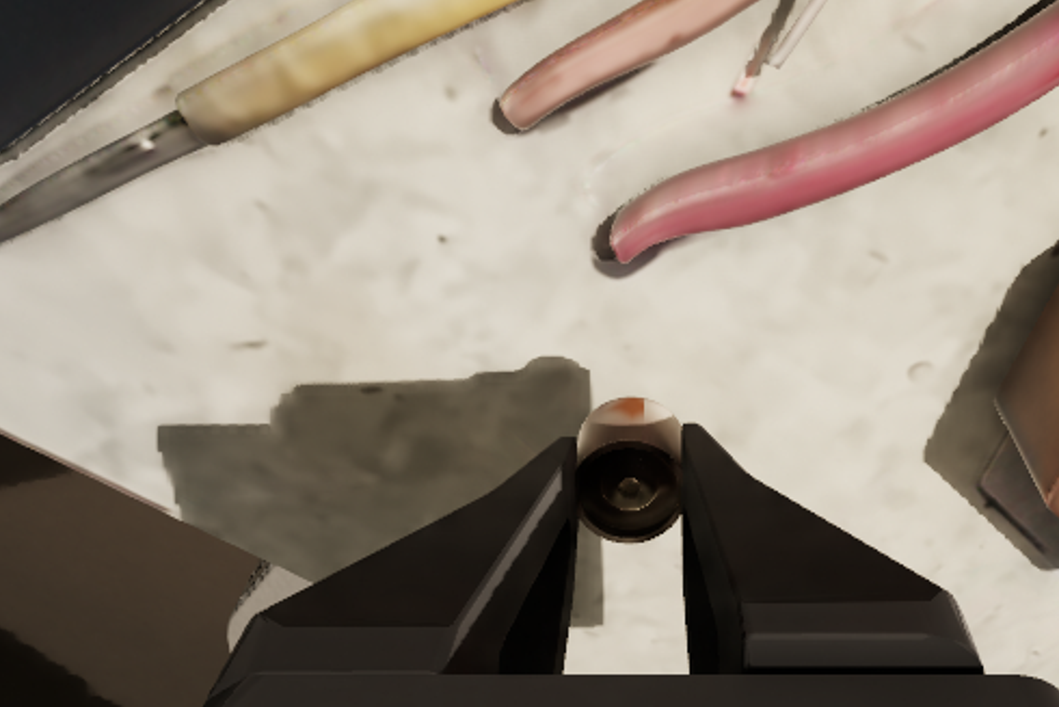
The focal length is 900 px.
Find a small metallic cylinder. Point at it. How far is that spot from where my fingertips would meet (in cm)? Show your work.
Where the fingertips would meet: at (629, 461), depth ≈ 15.3 cm
Small metallic cylinder: at (629, 494), depth ≈ 15.1 cm
Forward = object depth - fingertip depth = 15.1 - 15.3 = -0.2 cm
Right of the fingertips ≈ 0.0 cm
Down from the fingertips ≈ 0.5 cm
Distance = √(forward² + right² + down²) = √((-0.2)² + 0.0² + 0.5²) = 0.5 cm
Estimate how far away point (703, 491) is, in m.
0.11
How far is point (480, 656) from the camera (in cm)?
8.6
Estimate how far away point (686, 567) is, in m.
0.14
